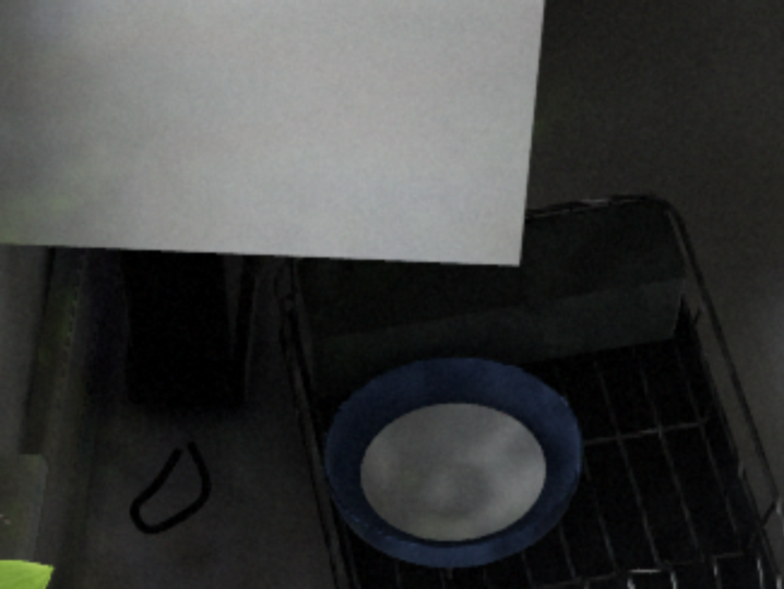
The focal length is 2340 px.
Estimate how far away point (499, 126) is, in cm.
117.9
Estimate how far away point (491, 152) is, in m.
1.198
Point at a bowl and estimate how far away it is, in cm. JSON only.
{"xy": [470, 448], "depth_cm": 167.0}
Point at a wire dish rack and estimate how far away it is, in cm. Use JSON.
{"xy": [604, 275], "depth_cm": 166.9}
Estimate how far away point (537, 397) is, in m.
1.666
